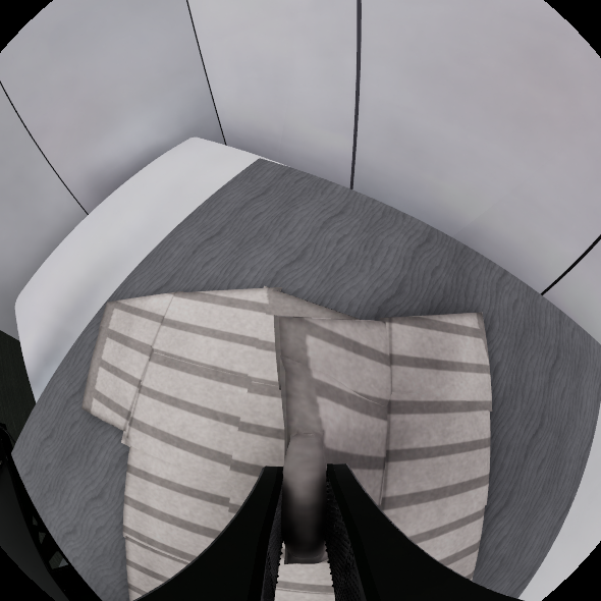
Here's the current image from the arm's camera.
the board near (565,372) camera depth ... 143mm
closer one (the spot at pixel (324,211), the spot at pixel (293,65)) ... the spot at pixel (324,211)
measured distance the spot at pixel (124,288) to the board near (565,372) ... 406mm
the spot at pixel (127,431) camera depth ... 148mm
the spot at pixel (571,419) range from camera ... 123mm
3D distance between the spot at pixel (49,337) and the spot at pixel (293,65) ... 620mm
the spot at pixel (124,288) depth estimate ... 212mm
